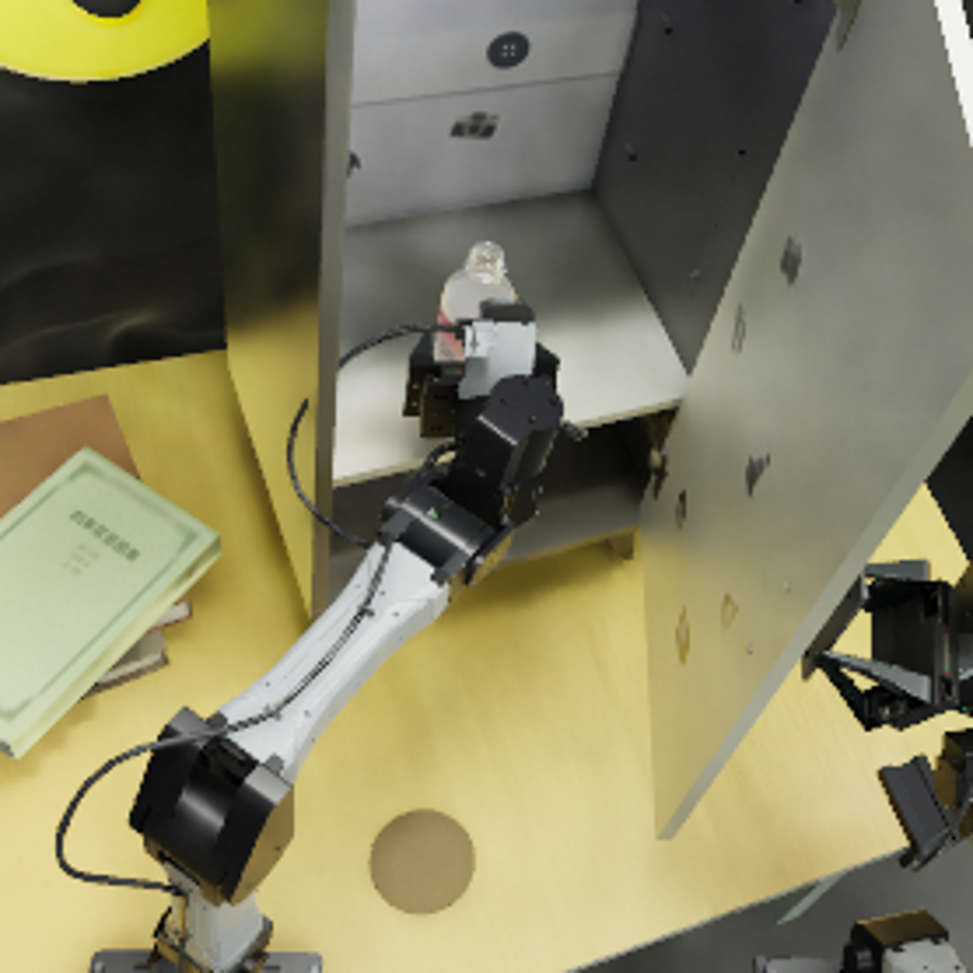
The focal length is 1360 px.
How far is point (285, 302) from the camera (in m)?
1.052
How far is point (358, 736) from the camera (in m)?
1.386
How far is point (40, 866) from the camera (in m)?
1.251
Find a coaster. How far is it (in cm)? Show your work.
Location: (432, 862)
Endpoints: (371, 861), (475, 861)
Size in pixels = 475 - 371 = 104 px
True size ≈ 10.0 cm
Depth = focal length × true size / size in pixels = 1360 × 10.0 / 104 = 130.8 cm
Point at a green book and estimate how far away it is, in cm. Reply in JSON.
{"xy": [19, 631], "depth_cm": 124.6}
